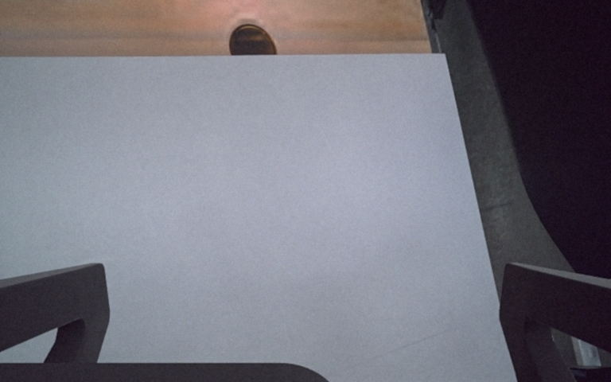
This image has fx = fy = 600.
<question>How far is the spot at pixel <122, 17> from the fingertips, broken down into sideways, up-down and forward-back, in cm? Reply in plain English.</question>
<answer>To get to the spot at pixel <122, 17>: 15.8 cm to the left, 3.2 cm up and 41.9 cm forward.</answer>
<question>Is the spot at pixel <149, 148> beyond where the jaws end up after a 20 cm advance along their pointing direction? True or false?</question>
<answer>True</answer>
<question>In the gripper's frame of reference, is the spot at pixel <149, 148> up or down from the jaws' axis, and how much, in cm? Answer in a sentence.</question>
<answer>The gripper's vertical error to the spot at pixel <149, 148>, expressed in its own frame, is 6.7 cm down.</answer>
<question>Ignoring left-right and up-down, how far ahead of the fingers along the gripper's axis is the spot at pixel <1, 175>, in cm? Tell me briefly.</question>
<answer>The spot at pixel <1, 175>: 28.8 cm.</answer>
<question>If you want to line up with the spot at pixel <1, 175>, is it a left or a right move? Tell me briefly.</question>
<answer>left</answer>
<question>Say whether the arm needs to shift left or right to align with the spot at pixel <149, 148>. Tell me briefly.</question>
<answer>Left, judging by the image.</answer>
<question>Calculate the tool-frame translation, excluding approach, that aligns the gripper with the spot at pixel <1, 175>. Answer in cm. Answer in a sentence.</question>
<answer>The alignment correction needed for the spot at pixel <1, 175> in the tool frame is 21.8 cm to the left and 6.8 cm down.</answer>
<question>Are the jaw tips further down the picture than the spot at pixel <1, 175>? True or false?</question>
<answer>True.</answer>
